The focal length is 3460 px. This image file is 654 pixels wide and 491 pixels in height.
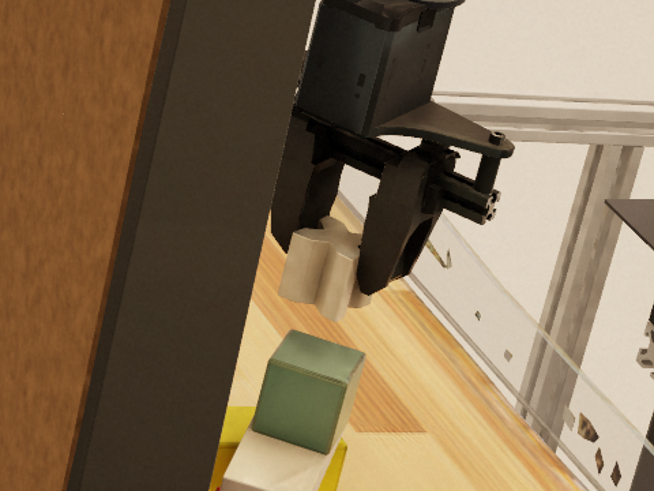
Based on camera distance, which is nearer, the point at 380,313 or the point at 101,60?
the point at 101,60

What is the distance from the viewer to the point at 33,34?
115.4cm

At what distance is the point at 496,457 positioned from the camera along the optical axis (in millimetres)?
1322

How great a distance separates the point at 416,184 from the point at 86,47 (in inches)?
4.86

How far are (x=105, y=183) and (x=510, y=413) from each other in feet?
1.015

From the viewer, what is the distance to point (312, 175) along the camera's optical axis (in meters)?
1.177

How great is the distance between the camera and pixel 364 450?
4.271 ft

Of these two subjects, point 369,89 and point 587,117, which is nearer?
point 369,89

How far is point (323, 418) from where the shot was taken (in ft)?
3.902

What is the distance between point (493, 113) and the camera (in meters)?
1.681

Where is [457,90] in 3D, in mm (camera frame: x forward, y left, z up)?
(1683, -63, 75)

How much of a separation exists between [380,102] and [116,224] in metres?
0.103

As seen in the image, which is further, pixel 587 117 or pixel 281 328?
pixel 587 117

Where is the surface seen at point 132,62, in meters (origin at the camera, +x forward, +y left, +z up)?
(1.080, 0.061, 0.057)

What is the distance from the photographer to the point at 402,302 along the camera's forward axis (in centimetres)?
143.0

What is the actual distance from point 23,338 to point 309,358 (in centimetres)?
10.3

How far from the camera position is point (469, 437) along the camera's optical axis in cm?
133.2
